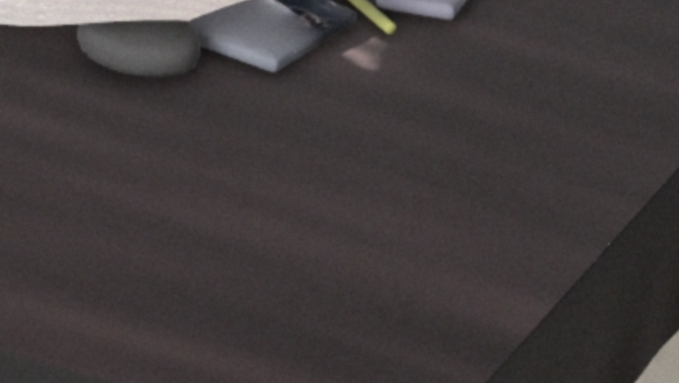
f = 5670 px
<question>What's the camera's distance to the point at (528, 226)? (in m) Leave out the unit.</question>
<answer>3.58</answer>
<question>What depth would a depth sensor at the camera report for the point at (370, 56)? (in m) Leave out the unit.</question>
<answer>3.77</answer>
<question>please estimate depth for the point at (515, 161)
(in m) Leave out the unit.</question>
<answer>3.65</answer>
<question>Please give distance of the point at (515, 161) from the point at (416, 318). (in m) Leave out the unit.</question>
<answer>0.22</answer>
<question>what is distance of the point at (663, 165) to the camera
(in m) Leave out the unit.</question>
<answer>3.66</answer>
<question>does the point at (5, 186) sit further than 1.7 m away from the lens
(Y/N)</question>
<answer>Y.</answer>
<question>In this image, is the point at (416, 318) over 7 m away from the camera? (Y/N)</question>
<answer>N.</answer>
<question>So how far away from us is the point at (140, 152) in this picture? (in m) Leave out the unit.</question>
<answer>3.63</answer>
